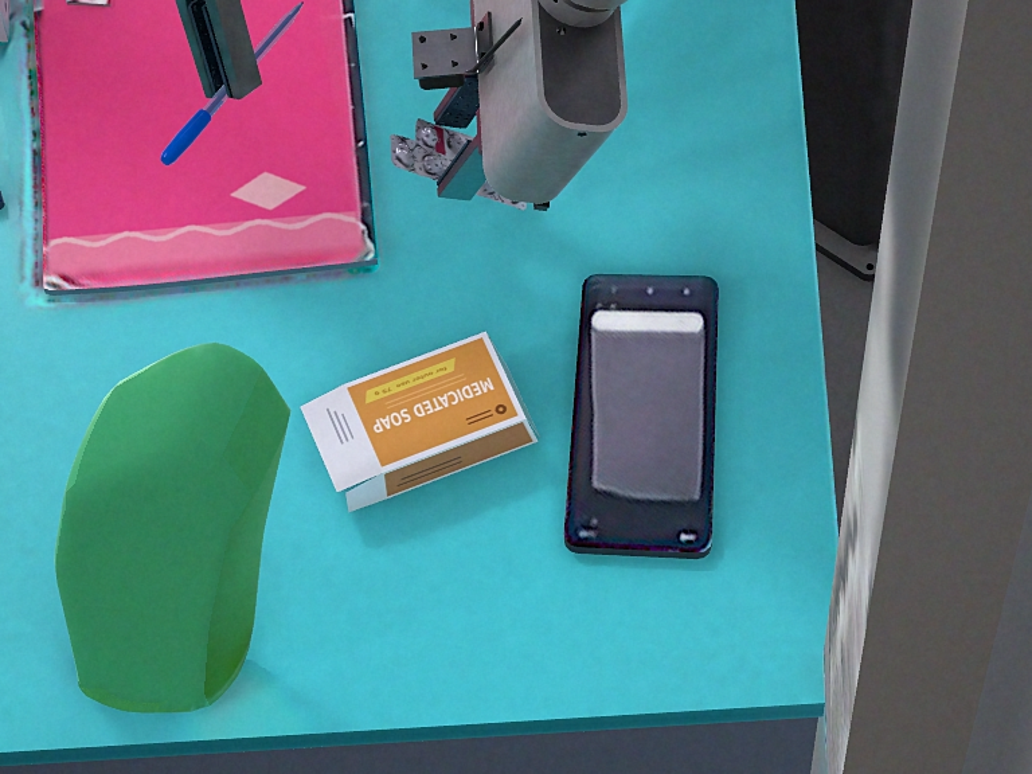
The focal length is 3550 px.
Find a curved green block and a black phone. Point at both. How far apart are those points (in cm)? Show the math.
Curved green block: pixel (164, 544), depth ~ 177.5 cm
Black phone: pixel (632, 448), depth ~ 193.2 cm
Offset across the image ~ 24.3 cm
Depth offset = 193.2 - 177.5 = 15.7 cm
Distance = sqrt(offset across the image**2 + depth offset**2) = sqrt(24.3**2 + 15.7**2) = 28.9 cm
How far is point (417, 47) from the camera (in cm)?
185.8
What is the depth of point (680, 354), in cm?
195.7
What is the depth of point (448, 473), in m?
1.934
